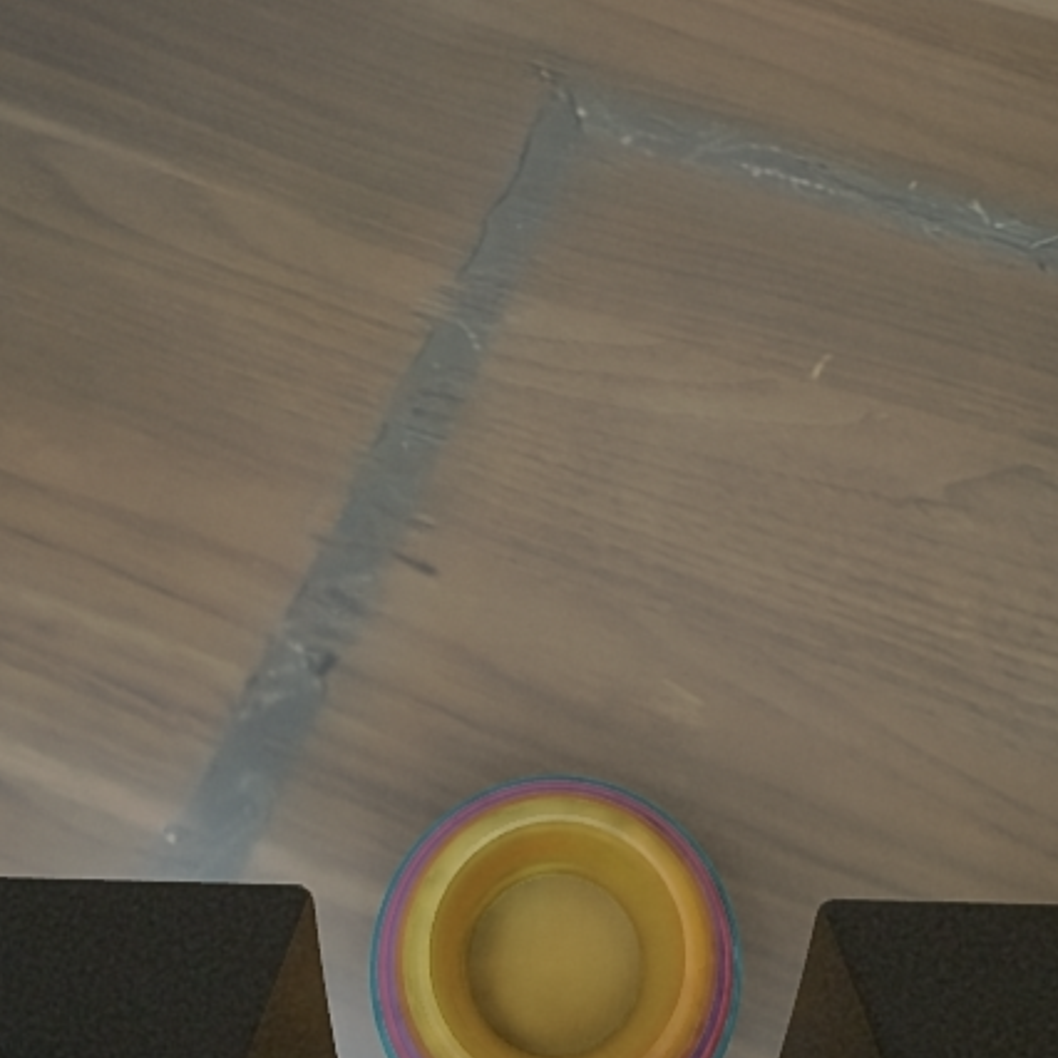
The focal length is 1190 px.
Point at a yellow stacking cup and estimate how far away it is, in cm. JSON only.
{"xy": [587, 897], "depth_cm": 25.9}
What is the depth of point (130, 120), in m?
0.37
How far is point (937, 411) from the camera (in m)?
0.34
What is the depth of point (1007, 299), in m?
0.35
